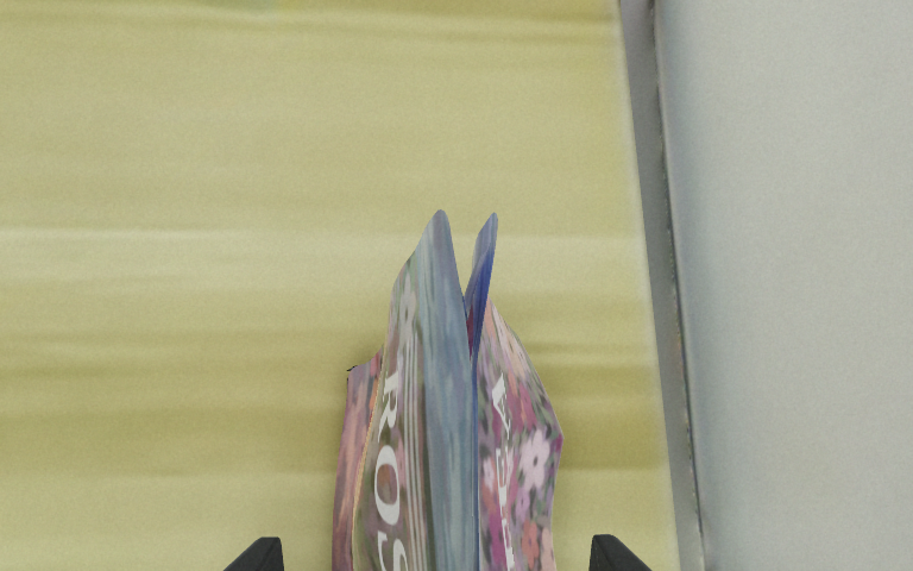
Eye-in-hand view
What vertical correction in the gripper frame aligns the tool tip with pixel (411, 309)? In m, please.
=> Up by 0.011 meters.
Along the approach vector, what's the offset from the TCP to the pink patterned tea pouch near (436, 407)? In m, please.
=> 0.039 meters.
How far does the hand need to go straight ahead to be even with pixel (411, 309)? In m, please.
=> 0.065 meters.
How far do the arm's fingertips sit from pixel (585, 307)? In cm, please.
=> 18.9 centimeters.
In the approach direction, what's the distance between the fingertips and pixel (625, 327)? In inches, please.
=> 6.8 inches.
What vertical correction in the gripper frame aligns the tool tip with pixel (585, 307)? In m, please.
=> Down by 0.041 meters.
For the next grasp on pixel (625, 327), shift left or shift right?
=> Right.
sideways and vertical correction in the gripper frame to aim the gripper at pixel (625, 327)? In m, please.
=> Right by 0.072 meters / down by 0.048 meters.
